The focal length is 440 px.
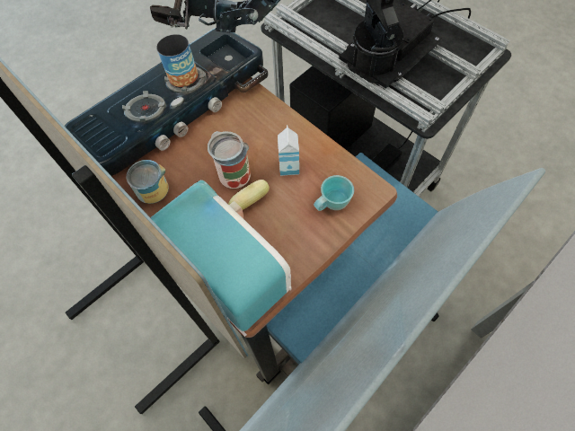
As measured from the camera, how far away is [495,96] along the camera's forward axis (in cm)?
181.1

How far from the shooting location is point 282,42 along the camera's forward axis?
1090mm

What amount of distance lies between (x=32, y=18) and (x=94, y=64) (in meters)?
0.476

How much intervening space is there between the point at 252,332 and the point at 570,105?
67.35 inches

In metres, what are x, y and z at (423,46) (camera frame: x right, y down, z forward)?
(0.305, -0.380, 0.995)

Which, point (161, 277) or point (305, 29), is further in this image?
point (305, 29)

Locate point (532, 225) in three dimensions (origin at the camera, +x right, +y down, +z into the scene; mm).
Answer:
(848, 36, 1536)

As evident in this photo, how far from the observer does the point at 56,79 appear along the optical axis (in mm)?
1920

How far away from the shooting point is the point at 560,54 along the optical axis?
1.911 metres

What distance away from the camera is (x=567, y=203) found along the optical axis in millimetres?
1574

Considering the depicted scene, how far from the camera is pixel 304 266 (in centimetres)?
77.9

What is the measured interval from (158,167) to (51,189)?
1.058 meters

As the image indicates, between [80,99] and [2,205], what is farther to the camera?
[80,99]

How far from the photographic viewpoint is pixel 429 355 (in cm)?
134.5

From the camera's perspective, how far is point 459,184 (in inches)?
63.84

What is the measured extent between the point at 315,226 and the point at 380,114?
1.107 meters

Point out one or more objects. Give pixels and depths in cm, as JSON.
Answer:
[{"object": "teal cup", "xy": [340, 196], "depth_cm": 84.0}, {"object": "dark blue toy stove", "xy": [112, 125], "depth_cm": 88.8}, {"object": "pale yellow corn", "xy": [256, 193], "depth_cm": 81.8}, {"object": "noodle soup can", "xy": [174, 44], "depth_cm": 89.4}]

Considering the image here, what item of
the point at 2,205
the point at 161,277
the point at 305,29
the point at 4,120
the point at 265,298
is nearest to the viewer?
the point at 265,298
